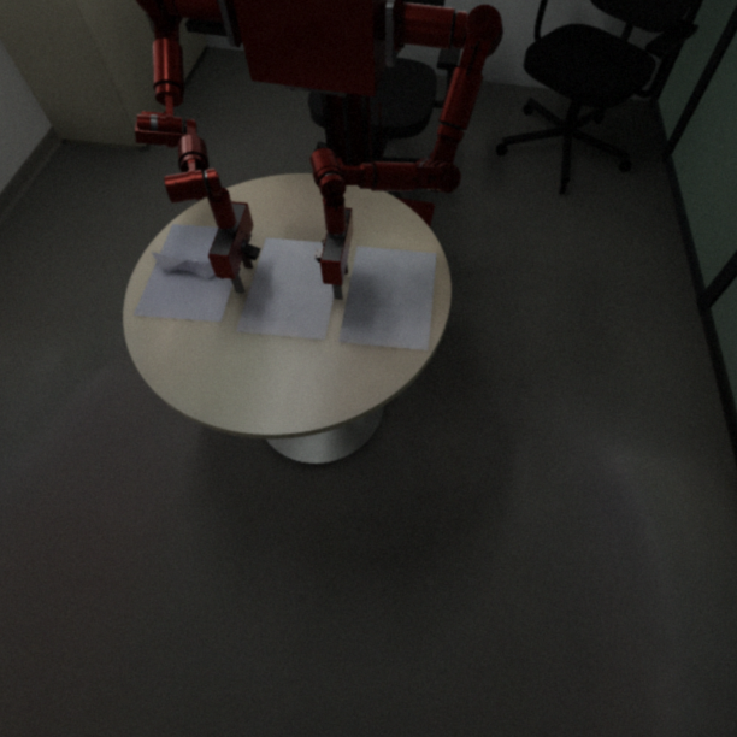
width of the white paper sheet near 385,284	0.7 ft
